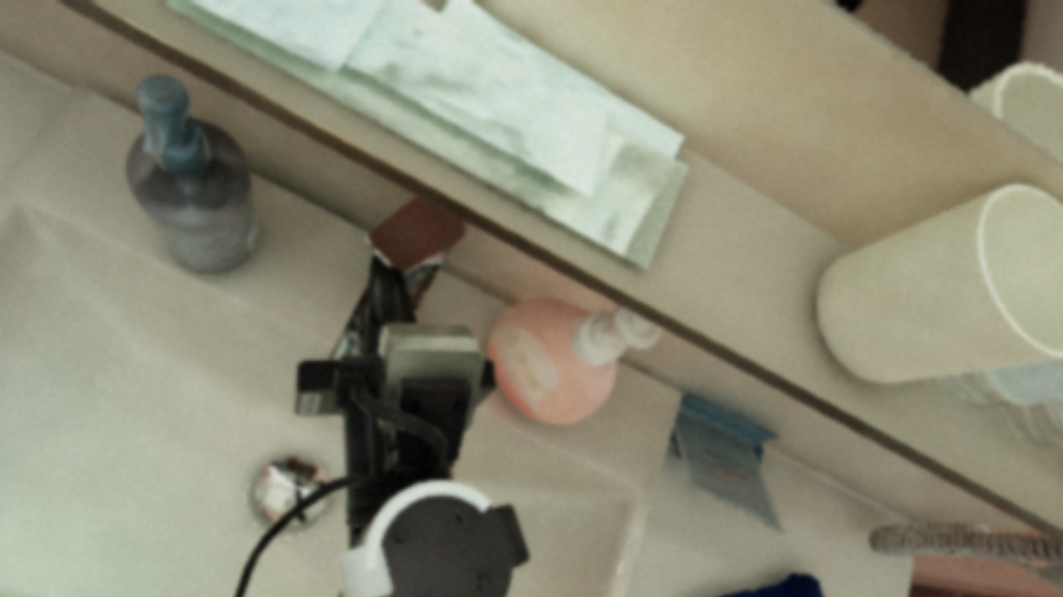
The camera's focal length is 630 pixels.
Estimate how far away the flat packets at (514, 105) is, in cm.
29.2
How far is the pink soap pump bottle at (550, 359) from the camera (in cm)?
49.1
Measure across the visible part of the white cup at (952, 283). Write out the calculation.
Real size ≈ 7.6 cm
Edges: (942, 213), (965, 371)
Apparent size = sqrt((965 - 942)^2 + (371 - 213)^2) = 160 px
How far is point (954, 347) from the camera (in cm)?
29.3
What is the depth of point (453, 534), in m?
0.243
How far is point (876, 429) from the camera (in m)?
0.356
